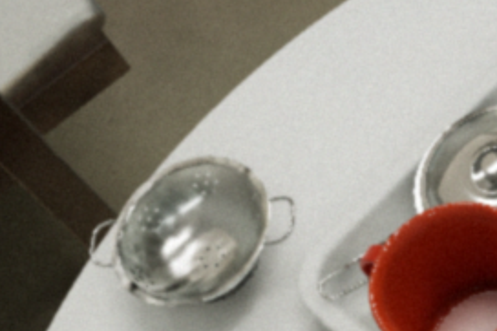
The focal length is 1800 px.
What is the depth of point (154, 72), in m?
2.175
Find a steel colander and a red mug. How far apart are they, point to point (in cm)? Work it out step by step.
Steel colander: at (189, 229), depth: about 109.4 cm
Red mug: at (443, 260), depth: about 98.3 cm
Gap across the image: about 15.3 cm
Depth gap = 109.4 - 98.3 = 11.1 cm
Distance = sqrt(gap across the image^2 + depth gap^2) = sqrt(15.3^2 + 11.1^2) = 18.9 cm
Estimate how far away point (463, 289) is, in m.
1.011
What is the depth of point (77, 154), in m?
2.149
